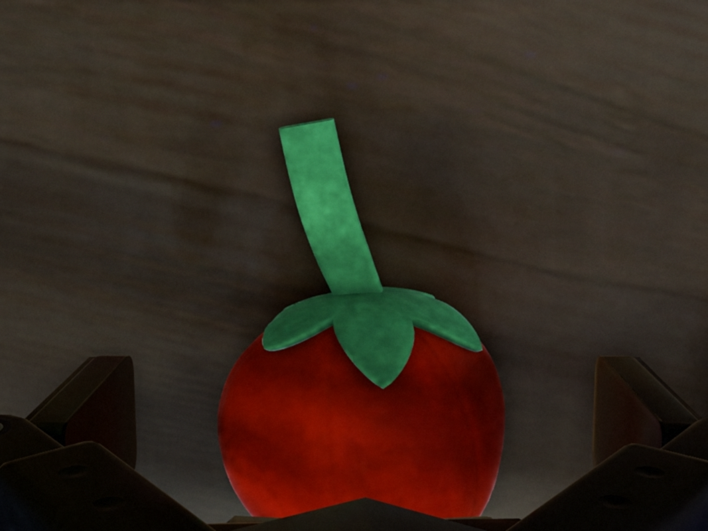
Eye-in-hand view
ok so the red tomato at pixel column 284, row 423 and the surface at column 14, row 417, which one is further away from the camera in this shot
the red tomato at pixel column 284, row 423

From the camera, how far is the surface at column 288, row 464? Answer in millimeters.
about 151 millimeters

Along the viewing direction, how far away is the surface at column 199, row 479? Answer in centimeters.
about 20.9 centimeters

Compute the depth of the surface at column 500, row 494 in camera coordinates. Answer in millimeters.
about 208 millimeters

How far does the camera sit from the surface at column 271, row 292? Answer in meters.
about 0.192 meters

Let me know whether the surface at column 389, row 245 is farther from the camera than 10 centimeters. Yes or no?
yes

